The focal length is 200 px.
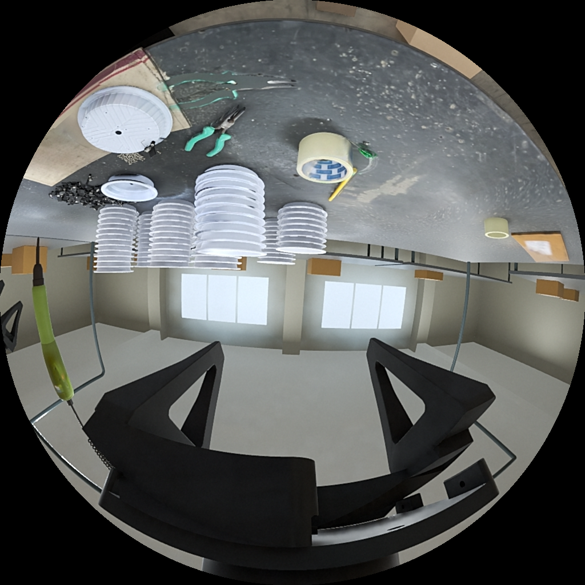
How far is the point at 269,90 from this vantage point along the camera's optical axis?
0.165 metres

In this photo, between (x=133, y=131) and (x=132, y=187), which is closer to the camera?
(x=133, y=131)

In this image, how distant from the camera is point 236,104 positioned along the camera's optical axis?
188 millimetres

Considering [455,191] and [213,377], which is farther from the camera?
[455,191]

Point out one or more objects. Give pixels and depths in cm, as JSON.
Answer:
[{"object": "light brown rectangular sheet", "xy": [175, 111], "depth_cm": 17.2}, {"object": "green handled pliers", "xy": [221, 124], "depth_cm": 22.1}]

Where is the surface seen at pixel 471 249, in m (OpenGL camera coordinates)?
(1.101, 0.262, -0.877)

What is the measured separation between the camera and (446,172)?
278 millimetres

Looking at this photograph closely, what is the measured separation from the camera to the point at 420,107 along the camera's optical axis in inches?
5.72

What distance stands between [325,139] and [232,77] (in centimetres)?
17.5

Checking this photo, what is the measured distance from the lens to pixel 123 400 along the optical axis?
41 millimetres

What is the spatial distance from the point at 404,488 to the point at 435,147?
42.2cm

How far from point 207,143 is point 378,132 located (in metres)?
0.302

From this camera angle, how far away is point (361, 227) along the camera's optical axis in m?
0.897

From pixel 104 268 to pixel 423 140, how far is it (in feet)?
3.129

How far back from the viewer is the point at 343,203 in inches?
23.78

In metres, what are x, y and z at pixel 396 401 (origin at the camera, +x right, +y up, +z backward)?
(0.055, -0.058, -0.087)

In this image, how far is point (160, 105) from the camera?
148 millimetres

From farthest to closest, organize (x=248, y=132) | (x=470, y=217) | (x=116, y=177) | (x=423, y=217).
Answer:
(x=423, y=217)
(x=470, y=217)
(x=116, y=177)
(x=248, y=132)
